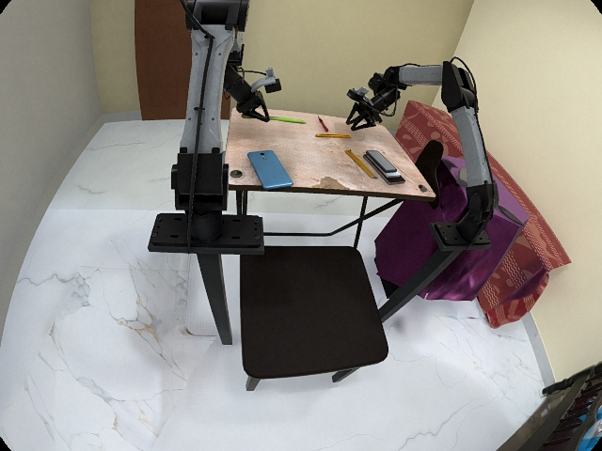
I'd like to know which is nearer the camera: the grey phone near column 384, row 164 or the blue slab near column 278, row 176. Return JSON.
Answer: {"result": "blue slab"}
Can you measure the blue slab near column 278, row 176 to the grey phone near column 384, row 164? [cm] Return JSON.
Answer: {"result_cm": 32.2}
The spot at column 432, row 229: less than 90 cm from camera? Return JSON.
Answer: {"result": true}
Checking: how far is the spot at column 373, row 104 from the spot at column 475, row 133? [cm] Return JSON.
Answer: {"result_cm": 36.0}
